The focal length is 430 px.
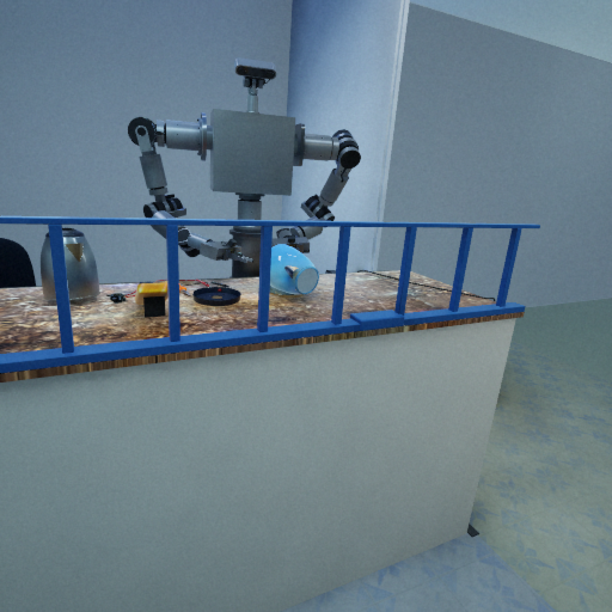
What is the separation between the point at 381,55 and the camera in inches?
85.96

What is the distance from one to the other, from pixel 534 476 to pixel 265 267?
77.71 inches

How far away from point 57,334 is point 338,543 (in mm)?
1111

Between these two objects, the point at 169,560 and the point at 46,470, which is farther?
the point at 169,560

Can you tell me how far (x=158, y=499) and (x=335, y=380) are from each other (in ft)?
1.827

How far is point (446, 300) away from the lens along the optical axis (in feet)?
5.185

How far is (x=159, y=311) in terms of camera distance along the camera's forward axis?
3.954 feet

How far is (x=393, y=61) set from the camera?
210.0cm

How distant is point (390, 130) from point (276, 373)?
158.7cm

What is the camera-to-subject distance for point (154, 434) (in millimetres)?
1036

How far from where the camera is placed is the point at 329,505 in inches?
54.38

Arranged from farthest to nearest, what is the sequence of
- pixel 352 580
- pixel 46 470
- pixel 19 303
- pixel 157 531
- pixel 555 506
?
pixel 555 506, pixel 352 580, pixel 19 303, pixel 157 531, pixel 46 470

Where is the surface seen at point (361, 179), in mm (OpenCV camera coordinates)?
(315, -714, 2426)

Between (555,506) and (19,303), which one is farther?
(555,506)

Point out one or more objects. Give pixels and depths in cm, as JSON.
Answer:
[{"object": "black round base plate", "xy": [197, 294], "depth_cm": 142.1}, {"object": "yellow digital multimeter", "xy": [155, 294], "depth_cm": 117.0}]

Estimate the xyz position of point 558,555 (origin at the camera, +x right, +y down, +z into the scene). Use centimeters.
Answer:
(102.4, 100.9, 173.4)

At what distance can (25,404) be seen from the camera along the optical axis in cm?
88.7

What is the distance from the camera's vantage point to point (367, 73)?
2.303m
